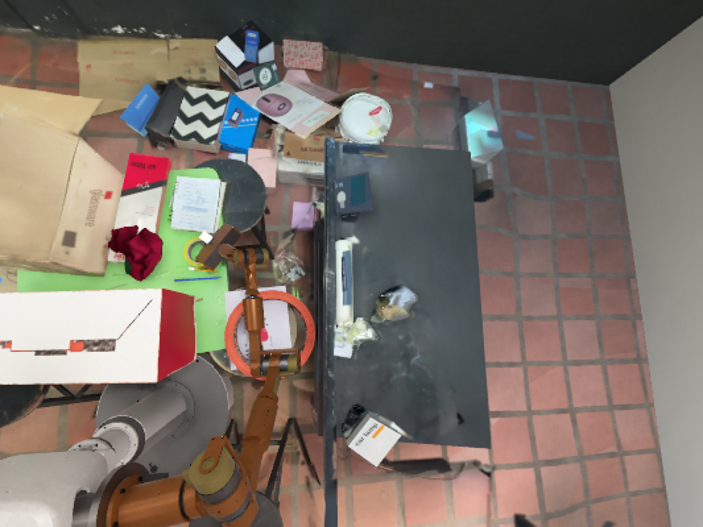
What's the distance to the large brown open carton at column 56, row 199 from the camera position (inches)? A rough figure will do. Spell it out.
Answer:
thirty-eight inches
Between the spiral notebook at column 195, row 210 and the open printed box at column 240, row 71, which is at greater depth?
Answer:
the open printed box
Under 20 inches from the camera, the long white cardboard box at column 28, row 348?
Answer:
no
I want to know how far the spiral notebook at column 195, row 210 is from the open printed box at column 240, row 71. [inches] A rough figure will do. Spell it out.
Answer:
forty-three inches
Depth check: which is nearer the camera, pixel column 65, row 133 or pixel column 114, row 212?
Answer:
pixel column 65, row 133
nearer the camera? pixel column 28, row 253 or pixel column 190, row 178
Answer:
pixel column 28, row 253
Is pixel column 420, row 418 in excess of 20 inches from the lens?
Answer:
yes
